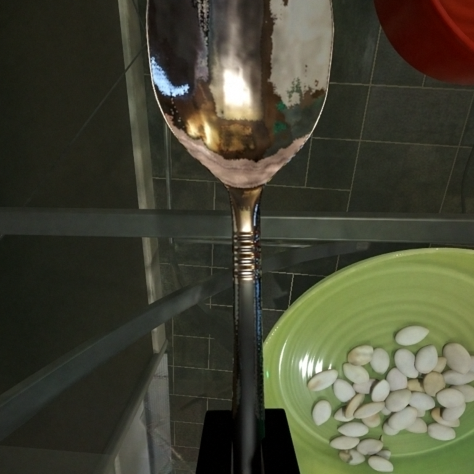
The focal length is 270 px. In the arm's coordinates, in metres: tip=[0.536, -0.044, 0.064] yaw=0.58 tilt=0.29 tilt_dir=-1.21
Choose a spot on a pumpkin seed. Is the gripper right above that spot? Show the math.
Pumpkin seed: at (433, 381)
Spot straight below the gripper: (250, 284)
Error right in the picture ≈ 0.114 m
Error up in the picture ≈ -0.059 m
Picture right, in the arm's axes = (cos(yaw), sin(yaw)) = (cos(0.58), sin(0.58)) = (0.836, 0.548)
Picture up, in the arm's axes = (-sin(yaw), cos(yaw)) = (-0.548, 0.836)
Move = error right × picture right + error up × picture up = 0.114 × (0.836, 0.548) + (-0.059) × (-0.548, 0.836) = (0.128, 0.013) m
New position = tip + move = (0.536, -0.044) + (0.128, 0.013) = (0.664, -0.031) m
Distance to move = √(0.128² + 0.013²) = 0.129 m
Lined up (within 0.02 m)? 0.129 ≥ 0.02, so no
